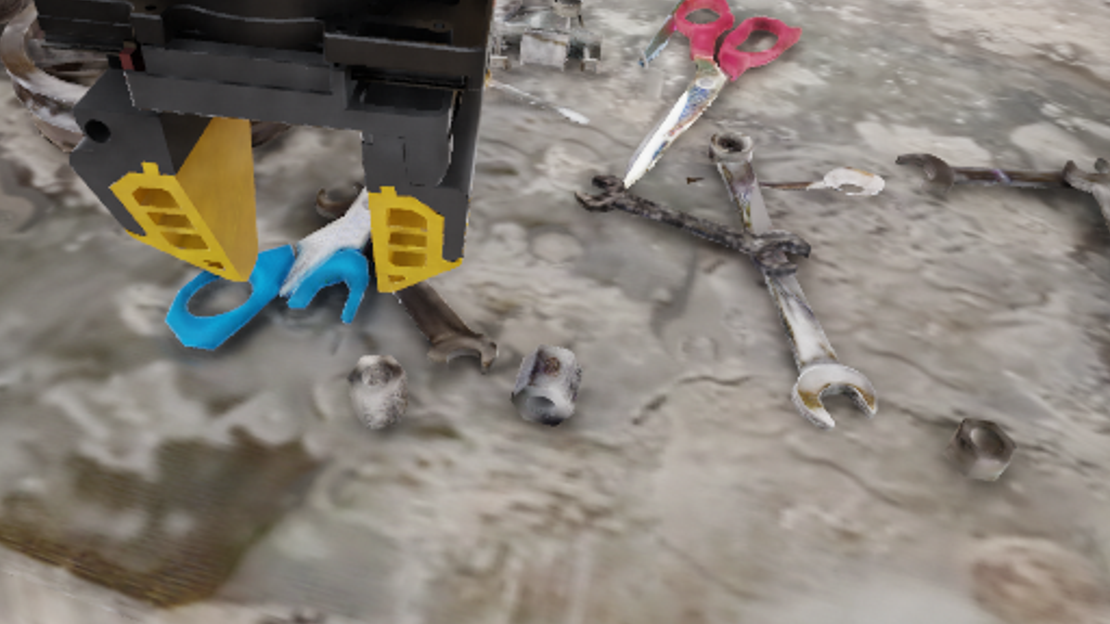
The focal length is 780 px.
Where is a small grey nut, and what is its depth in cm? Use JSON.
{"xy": [378, 410], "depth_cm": 26.6}
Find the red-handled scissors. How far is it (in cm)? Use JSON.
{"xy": [701, 48], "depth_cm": 46.5}
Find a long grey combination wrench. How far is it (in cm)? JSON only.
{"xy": [811, 347], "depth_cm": 30.2}
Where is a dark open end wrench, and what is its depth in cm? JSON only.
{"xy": [757, 248], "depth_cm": 33.7}
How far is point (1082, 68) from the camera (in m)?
0.50
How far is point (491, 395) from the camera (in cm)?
28.6
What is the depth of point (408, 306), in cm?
31.1
